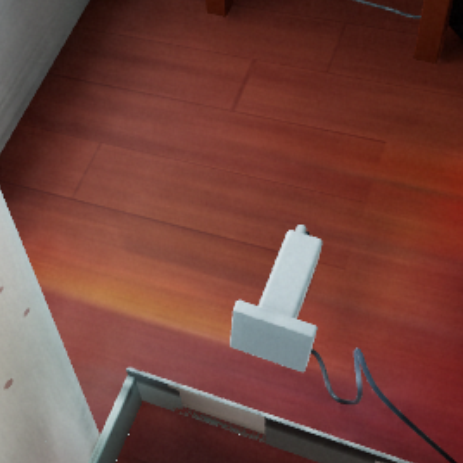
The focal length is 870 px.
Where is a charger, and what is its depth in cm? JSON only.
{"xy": [296, 270], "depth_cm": 92.0}
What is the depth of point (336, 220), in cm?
133.5
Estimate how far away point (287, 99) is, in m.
1.479
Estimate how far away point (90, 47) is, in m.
1.619
